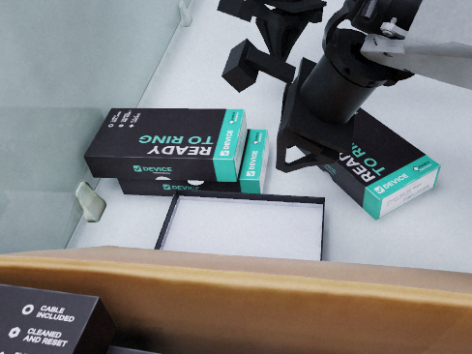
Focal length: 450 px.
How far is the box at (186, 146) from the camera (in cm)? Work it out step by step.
True size ≈ 20.4 cm
Edges: (89, 146), (243, 146)
Size in pixels = 243 - 89 = 154 px
Depth = focal length * true size / size in pixels = 450 * 20.4 / 154 = 59.6 cm
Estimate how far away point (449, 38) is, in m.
0.27
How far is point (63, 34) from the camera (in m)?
0.54
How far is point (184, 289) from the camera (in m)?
0.30
